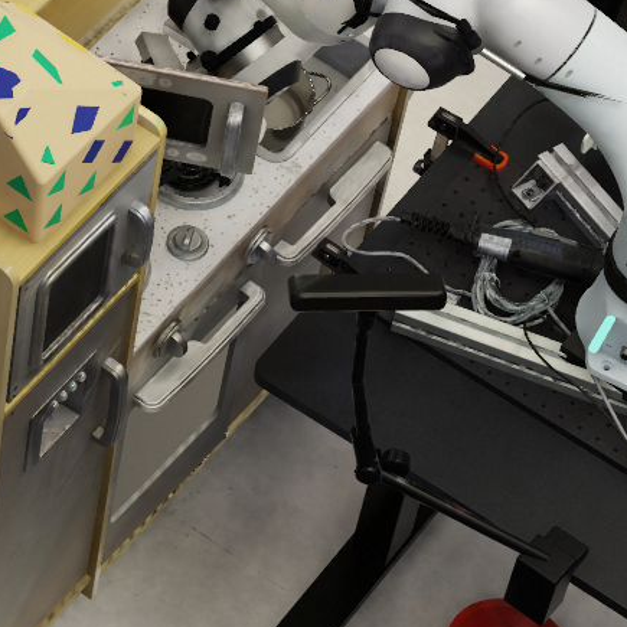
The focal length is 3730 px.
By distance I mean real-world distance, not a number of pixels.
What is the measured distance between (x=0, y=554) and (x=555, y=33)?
102.2 centimetres

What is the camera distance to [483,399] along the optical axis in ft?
14.48

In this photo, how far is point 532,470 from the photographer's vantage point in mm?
4363

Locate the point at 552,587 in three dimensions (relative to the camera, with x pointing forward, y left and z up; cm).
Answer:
(422.9, -27.1, -31.0)

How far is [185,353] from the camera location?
4.64 m

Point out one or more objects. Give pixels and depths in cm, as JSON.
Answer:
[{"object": "large multicolour block", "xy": [71, 108], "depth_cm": 401.6}, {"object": "freezer door", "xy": [81, 297], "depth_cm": 426.5}, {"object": "grey cable", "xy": [480, 277], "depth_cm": 447.4}, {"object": "black cylinder", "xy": [499, 244], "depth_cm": 448.0}]

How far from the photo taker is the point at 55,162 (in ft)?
13.13

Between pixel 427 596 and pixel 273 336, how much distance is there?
41.1 centimetres

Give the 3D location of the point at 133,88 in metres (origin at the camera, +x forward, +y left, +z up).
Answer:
(4.073, 0.197, 0.245)

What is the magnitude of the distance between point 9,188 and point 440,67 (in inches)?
19.28

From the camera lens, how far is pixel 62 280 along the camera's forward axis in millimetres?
4175

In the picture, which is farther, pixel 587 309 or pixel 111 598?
pixel 111 598

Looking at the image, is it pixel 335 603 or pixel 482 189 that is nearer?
pixel 482 189

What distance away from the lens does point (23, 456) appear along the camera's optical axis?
443.0 centimetres

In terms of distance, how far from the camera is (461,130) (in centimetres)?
459.3

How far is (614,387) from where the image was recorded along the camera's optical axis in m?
4.38

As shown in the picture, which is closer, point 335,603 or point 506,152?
point 506,152

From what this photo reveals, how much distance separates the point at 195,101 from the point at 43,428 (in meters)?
0.46
